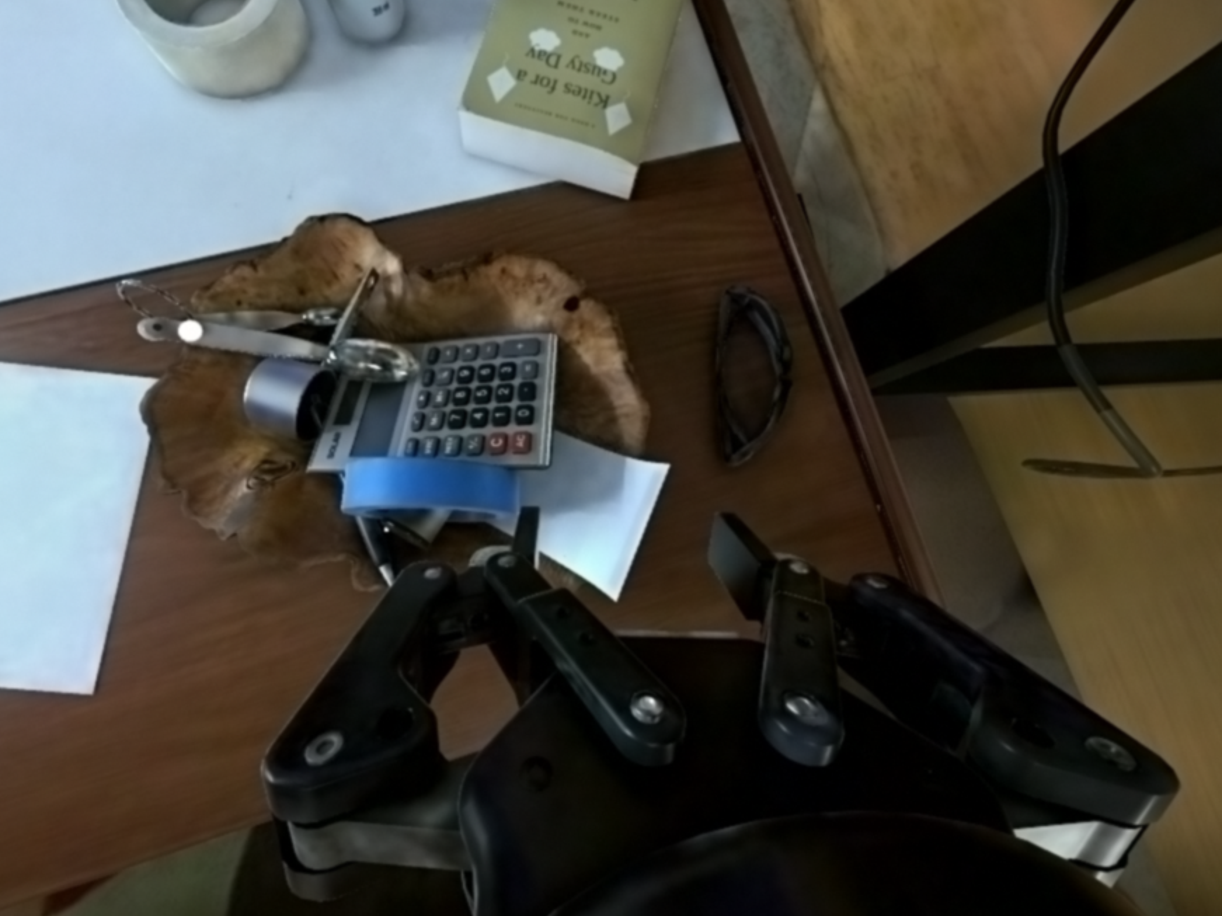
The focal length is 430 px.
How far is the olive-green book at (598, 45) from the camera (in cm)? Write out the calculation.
Actual span ≈ 13.8 cm
Edge pixels: (491, 14), (667, 65)
Apparent span = √((667 - 491)² + (65 - 14)²) = 183 px
Depth = focal length × actual span / apparent span = 430 × 13.8 / 183 = 32.4 cm
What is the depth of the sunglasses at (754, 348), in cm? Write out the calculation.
Actual span ≈ 11.7 cm
Edge pixels: (754, 290), (754, 452)
Apparent span = 452 - 290 = 162 px
Depth = focal length × actual span / apparent span = 430 × 11.7 / 162 = 31.1 cm
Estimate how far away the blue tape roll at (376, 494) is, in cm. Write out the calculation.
Actual span ≈ 9.0 cm
Edge pixels: (343, 485), (519, 492)
Apparent span = √((519 - 343)² + (492 - 485)²) = 176 px
Depth = focal length × actual span / apparent span = 430 × 9.0 / 176 = 22.0 cm
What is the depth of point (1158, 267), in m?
0.278
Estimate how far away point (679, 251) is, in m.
0.345
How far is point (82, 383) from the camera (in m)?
0.305
